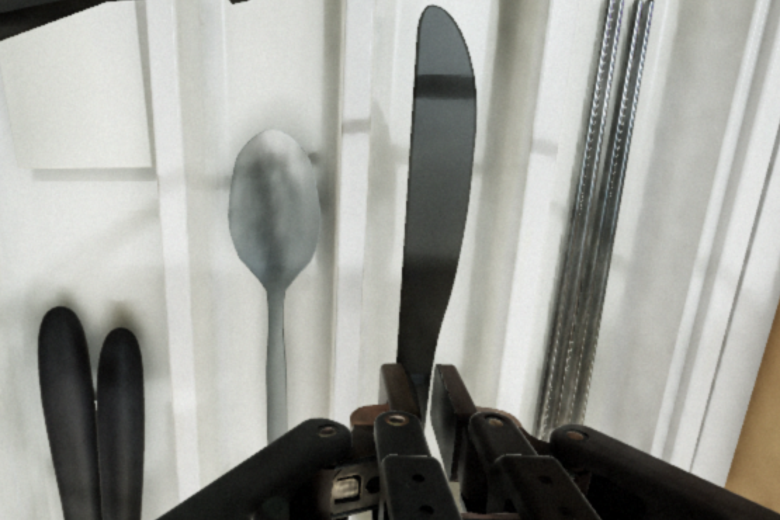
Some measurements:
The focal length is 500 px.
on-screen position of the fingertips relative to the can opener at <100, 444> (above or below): above
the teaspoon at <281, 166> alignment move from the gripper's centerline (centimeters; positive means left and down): 4.8, -7.4
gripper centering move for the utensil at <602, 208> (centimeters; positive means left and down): -8.5, -5.7
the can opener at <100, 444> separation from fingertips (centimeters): 14.6
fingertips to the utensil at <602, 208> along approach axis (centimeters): 5.2
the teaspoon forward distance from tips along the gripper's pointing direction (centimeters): 5.3
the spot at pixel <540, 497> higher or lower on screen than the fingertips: lower
